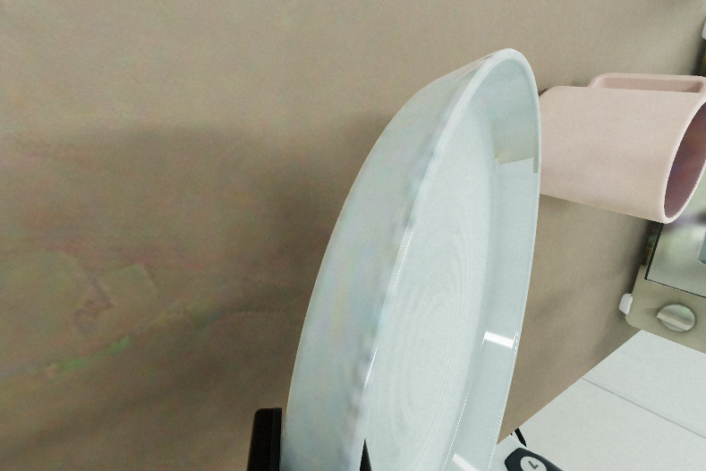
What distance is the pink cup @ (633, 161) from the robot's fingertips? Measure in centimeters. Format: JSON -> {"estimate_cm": 28.1}
